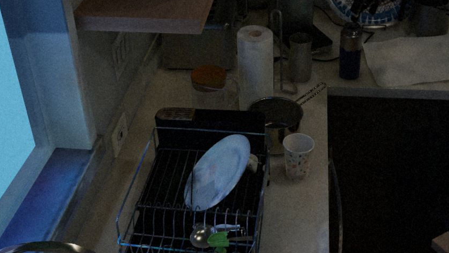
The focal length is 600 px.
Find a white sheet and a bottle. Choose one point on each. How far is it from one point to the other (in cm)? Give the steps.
White sheet: pixel (400, 68), depth ≈ 215.9 cm
Bottle: pixel (347, 53), depth ≈ 206.6 cm
Offset in the image plane ≈ 22.0 cm
Depth offset = 215.9 − 206.6 = 9.3 cm
Distance = √(offset in the image plane² + depth offset²) = √(22.0² + 9.3²) = 23.9 cm
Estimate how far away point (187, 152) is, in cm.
170.9
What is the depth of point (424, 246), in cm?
242.4
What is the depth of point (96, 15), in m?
1.46
